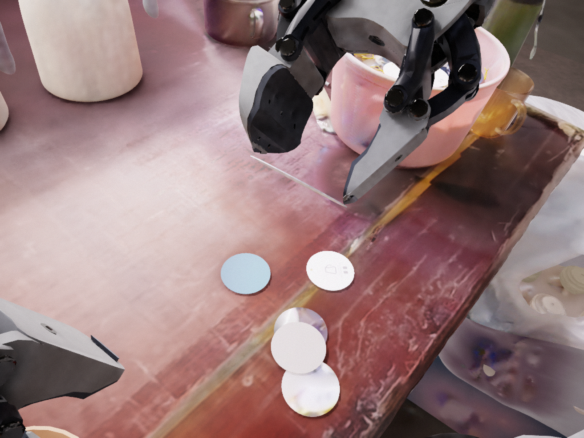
The tag located at 332,269 nearer to the lens than the white disc located at 318,388? Answer yes or no. No.
nearer the camera? the spot at 54,21 or the spot at 410,397 The spot at 54,21.
How far do you reckon the white disc located at 318,388 is from the spot at 54,21? 533 mm.
What's the 3D distance the spot at 497,392 to the tag located at 332,269? 525 mm.
